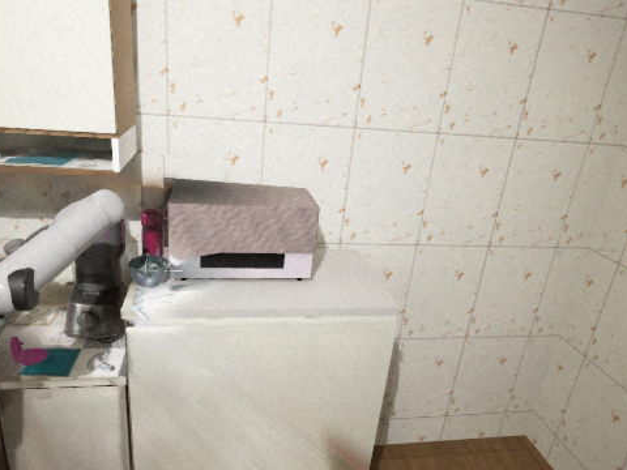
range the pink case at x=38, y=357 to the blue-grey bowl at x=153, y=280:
0.42 m
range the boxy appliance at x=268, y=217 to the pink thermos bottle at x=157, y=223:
0.40 m
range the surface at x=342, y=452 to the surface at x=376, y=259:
0.73 m
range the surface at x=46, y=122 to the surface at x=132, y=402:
0.82 m
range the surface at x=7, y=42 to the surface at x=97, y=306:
0.78 m
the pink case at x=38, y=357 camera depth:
1.33 m
